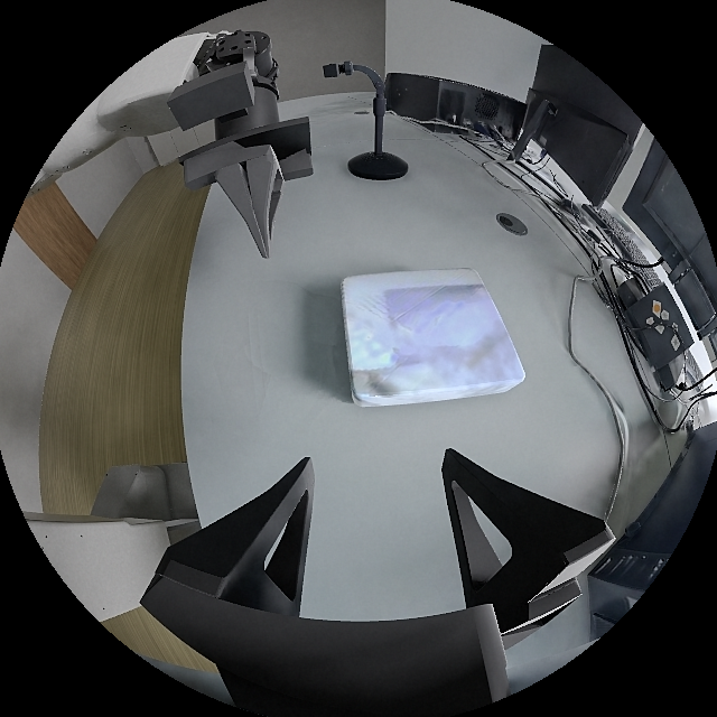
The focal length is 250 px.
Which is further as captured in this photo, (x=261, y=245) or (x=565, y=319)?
(x=565, y=319)

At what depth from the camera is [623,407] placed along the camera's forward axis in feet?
0.641

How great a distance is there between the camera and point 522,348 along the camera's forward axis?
0.231m

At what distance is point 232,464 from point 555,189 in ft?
2.585

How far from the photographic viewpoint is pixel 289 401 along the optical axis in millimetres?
215

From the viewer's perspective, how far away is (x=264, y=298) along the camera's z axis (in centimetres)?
26.1

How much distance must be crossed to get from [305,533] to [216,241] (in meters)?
0.385

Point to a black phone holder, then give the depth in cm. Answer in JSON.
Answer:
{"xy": [378, 169], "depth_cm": 35.1}

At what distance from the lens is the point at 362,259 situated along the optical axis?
0.281m

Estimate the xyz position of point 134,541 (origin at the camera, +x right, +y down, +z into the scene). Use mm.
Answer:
(-443, 363, 268)

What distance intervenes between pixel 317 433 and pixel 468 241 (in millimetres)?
301

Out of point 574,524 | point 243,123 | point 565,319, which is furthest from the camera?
point 565,319

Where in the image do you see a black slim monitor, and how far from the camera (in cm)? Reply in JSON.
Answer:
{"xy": [589, 188], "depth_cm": 24.9}

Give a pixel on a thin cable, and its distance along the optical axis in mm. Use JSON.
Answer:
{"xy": [608, 305], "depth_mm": 248}

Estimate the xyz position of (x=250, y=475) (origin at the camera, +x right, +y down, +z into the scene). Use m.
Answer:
(-0.092, 0.100, 0.188)

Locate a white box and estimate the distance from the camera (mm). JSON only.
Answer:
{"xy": [433, 348], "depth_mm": 190}

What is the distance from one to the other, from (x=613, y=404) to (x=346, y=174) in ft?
1.770

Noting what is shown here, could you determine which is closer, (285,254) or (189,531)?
(285,254)

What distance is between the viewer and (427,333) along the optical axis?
0.643ft

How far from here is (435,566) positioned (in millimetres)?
153

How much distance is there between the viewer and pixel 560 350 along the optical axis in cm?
23.0
